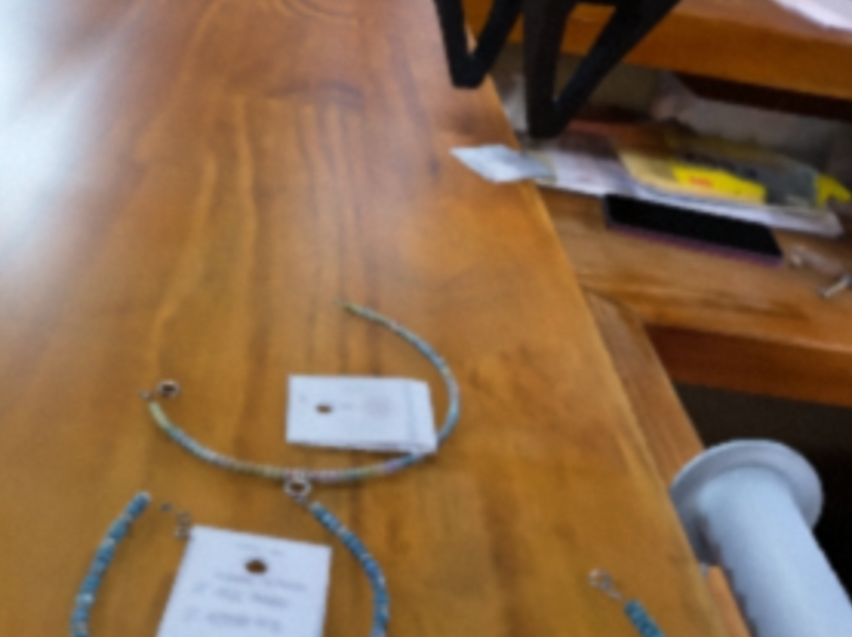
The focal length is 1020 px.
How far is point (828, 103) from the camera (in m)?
1.132
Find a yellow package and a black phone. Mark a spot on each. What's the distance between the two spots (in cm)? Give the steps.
Yellow package: pixel (708, 155), depth ≈ 105.5 cm
Black phone: pixel (742, 238), depth ≈ 94.2 cm
Gap in the image plane ≈ 8.4 cm
Depth gap = 105.5 - 94.2 = 11.3 cm
Distance = √(gap in the image plane² + depth gap²) = √(8.4² + 11.3²) = 14.1 cm
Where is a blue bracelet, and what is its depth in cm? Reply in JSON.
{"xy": [367, 564], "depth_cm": 21.5}
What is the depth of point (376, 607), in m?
0.205
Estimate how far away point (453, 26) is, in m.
0.448
